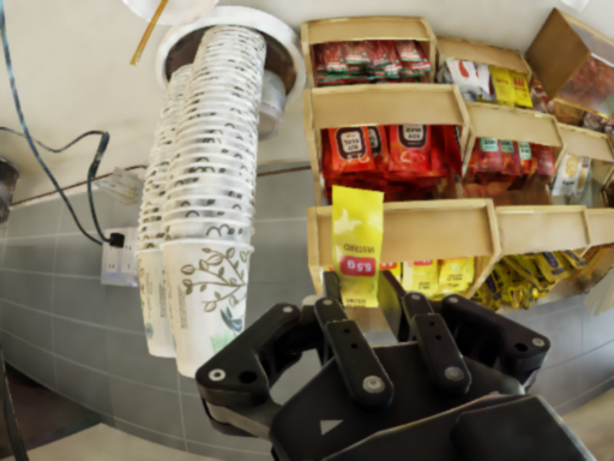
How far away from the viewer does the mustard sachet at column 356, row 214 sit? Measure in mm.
~157 millimetres

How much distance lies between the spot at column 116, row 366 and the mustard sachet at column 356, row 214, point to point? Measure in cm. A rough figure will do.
~58 centimetres

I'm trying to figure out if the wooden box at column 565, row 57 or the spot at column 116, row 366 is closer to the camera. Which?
the wooden box at column 565, row 57

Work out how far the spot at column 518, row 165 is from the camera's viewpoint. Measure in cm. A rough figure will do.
~27 centimetres

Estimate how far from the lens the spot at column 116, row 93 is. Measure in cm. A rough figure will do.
~38 centimetres

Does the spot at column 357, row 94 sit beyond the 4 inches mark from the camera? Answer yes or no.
yes

